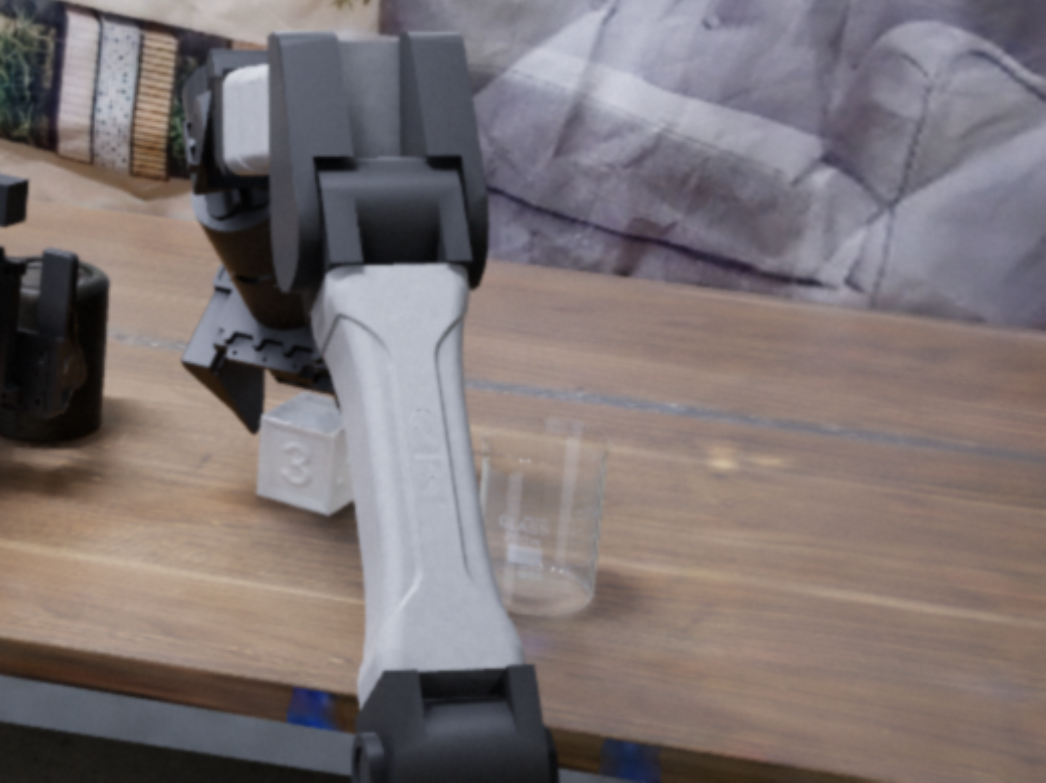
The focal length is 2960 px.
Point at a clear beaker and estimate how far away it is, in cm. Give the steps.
Position in the image: (533, 496)
Endpoints: (546, 416), (546, 613)
Apparent size = 613 − 416 = 197 px
Actual size ≈ 11.6 cm
Distance = focal length × actual size ÷ apparent size = 2960 × 11.6 ÷ 197 = 174.3 cm
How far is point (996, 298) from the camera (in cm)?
218.2
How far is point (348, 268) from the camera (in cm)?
132.9
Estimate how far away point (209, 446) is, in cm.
188.3
